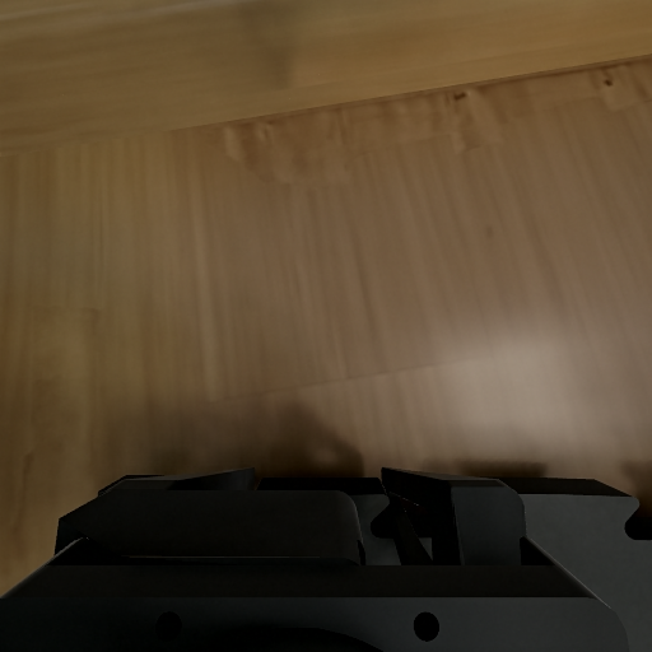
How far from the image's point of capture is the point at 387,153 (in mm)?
182

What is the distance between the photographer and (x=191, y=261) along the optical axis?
0.561 ft

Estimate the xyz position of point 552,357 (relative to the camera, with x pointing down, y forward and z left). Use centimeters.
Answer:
(2.1, 15.8, -14.9)

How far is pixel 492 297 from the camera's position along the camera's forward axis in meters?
0.164

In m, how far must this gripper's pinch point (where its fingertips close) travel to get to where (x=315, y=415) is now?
0.035

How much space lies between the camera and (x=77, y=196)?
180 millimetres

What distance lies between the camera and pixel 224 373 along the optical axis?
159 mm

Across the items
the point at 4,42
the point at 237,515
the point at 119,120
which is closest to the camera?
the point at 237,515

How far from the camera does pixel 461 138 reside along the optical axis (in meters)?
0.183

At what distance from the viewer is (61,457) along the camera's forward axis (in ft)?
0.499

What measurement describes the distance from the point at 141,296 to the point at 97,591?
0.171 meters

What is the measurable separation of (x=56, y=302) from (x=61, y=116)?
0.130 m

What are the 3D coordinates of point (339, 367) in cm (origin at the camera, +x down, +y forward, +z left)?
(2.7, 15.8, -0.9)

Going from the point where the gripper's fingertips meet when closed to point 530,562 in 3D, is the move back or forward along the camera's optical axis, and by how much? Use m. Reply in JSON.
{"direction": "back", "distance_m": 0.087}

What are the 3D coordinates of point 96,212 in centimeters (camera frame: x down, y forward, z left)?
(-8.5, 17.8, 17.1)

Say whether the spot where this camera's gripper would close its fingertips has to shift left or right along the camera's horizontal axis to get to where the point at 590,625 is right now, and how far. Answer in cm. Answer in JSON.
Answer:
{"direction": "right", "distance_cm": 4.5}

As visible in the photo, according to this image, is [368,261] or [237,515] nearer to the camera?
[237,515]

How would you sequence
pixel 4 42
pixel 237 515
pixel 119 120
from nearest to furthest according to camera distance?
pixel 237 515
pixel 4 42
pixel 119 120

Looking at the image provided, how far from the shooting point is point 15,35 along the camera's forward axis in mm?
128

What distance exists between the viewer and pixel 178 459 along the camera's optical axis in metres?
0.151

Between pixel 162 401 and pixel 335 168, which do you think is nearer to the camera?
pixel 162 401

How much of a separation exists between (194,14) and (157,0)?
0.057ft

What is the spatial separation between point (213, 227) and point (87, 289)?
0.323 feet

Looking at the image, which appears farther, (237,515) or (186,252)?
(186,252)

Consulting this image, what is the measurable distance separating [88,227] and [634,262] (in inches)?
15.44

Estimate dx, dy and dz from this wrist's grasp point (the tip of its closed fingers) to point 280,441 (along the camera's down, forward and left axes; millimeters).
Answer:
(-14, 17, 24)

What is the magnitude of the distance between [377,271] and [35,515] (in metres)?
0.267
